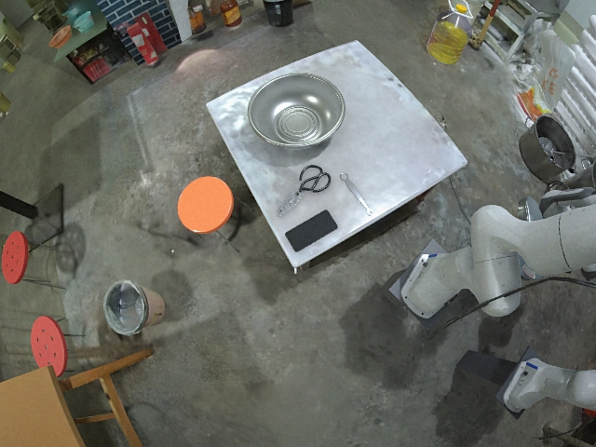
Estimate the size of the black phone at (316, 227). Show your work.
Physical size ~ 16.6 cm
Edges: (289, 243), (333, 218)
Size in the image = sqrt((333 - 289)**2 + (243 - 218)**2) = 51 px
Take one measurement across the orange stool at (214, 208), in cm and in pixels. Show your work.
Physical size ~ 22.5 cm
Edges: (205, 233), (225, 183)
Size in the image = sqrt((225 - 205)**2 + (233 - 183)**2) = 54 px
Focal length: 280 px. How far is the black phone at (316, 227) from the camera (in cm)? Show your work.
Depth = focal length * physical size / size in the image = 280 * 16.6 / 51 = 91.1 cm
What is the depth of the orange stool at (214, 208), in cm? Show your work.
Depth = focal length * physical size / size in the image = 280 * 22.5 / 54 = 116.7 cm
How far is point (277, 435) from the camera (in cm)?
115.2
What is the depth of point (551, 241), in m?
0.354
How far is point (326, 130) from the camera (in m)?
1.017
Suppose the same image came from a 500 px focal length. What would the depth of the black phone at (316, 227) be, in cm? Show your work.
Depth = focal length * physical size / size in the image = 500 * 16.6 / 51 = 162.7 cm
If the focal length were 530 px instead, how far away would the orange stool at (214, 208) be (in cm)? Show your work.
Depth = focal length * physical size / size in the image = 530 * 22.5 / 54 = 220.8 cm
